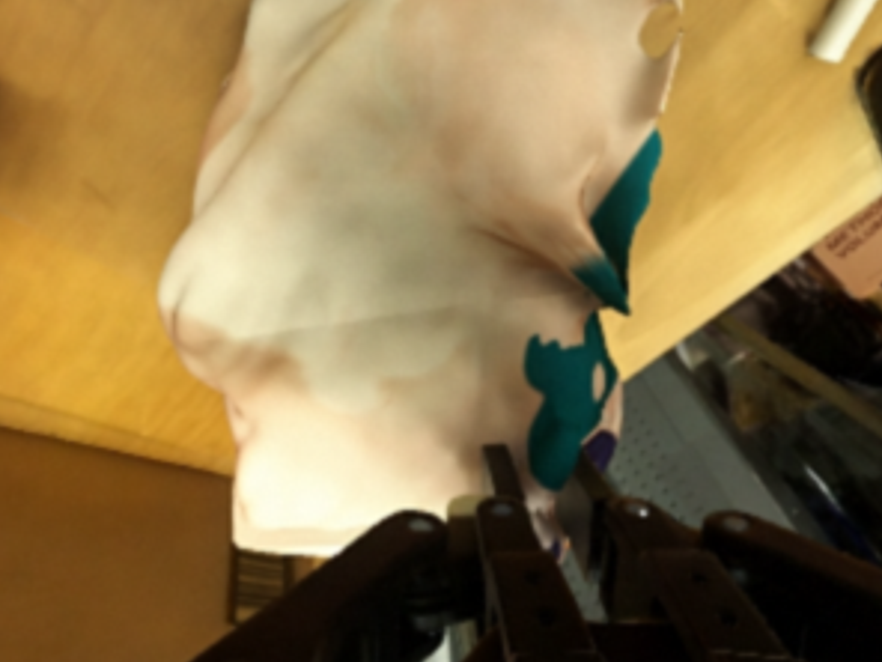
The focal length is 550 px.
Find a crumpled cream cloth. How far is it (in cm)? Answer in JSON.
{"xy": [519, 141], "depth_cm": 12.6}
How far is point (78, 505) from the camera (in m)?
0.264
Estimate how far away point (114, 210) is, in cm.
20.8
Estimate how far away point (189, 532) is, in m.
0.288
